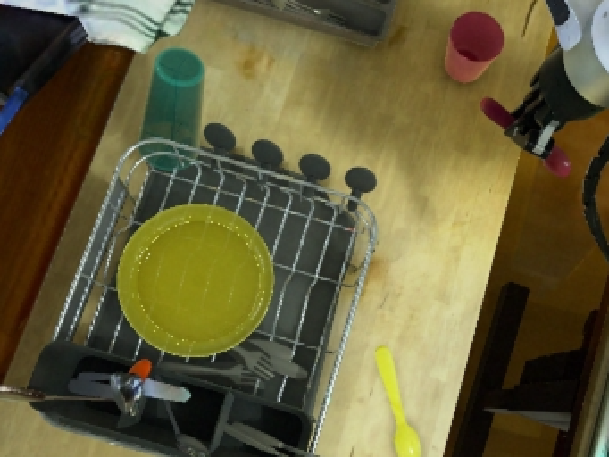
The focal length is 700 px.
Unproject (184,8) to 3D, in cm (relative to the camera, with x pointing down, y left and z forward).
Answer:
(-27.3, 14.7, 90.4)

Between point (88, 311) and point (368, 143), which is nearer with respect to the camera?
point (88, 311)

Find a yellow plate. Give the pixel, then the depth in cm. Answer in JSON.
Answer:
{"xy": [216, 254], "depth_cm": 87.7}

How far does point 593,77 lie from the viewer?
0.587 m

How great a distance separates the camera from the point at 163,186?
96.9 cm

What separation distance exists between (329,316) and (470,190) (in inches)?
11.09

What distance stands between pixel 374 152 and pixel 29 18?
1.497 feet

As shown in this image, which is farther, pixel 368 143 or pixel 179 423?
pixel 368 143

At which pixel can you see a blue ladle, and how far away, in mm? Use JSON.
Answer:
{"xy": [2, 58], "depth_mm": 803}

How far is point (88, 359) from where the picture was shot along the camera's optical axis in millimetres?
874

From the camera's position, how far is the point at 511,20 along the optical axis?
105.3 cm

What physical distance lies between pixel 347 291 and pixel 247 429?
0.232 m

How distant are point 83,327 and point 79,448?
6.03 inches

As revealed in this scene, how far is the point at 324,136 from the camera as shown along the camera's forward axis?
3.290ft

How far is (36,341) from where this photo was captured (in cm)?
92.9

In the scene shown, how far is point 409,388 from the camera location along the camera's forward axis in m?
0.918

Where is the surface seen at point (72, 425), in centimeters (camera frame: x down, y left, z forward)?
(21.8, 25.3, 78.4)

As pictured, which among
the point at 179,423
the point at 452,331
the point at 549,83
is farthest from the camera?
the point at 452,331

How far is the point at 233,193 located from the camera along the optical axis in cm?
93.5
